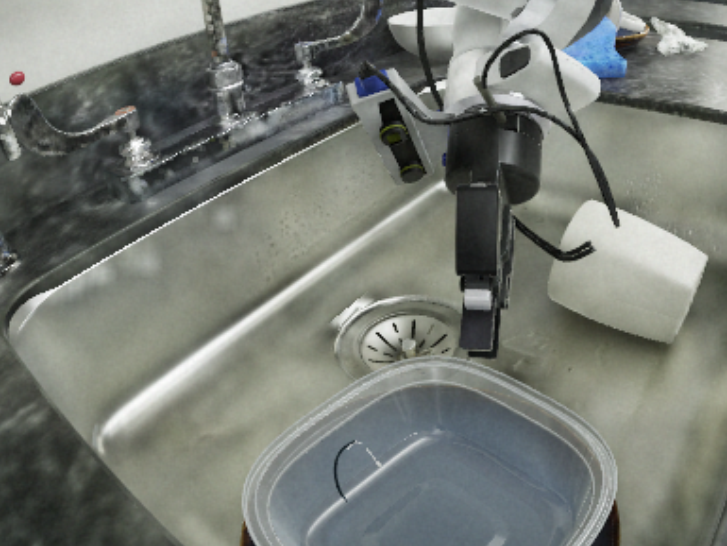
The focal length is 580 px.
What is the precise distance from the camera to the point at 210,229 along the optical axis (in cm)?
45.8

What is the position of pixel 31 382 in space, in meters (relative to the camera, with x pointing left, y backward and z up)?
(0.173, -0.266, -0.058)

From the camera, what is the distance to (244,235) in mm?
487

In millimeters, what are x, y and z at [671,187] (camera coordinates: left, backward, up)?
(-311, -524, 84)

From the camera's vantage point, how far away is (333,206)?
56.1 cm

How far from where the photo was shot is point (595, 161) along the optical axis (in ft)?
1.11

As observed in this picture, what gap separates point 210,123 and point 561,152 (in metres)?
0.37

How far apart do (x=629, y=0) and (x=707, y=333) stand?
2.997 feet

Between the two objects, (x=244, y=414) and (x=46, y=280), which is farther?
(x=244, y=414)

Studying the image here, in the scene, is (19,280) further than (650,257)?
No

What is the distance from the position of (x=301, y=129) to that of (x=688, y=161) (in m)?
0.38

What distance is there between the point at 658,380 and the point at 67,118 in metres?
0.53

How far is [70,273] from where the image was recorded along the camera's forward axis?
37.4cm

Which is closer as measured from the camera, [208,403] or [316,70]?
[208,403]

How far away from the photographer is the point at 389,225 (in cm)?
61.6

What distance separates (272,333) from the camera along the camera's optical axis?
1.651 ft

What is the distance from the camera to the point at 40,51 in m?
0.42
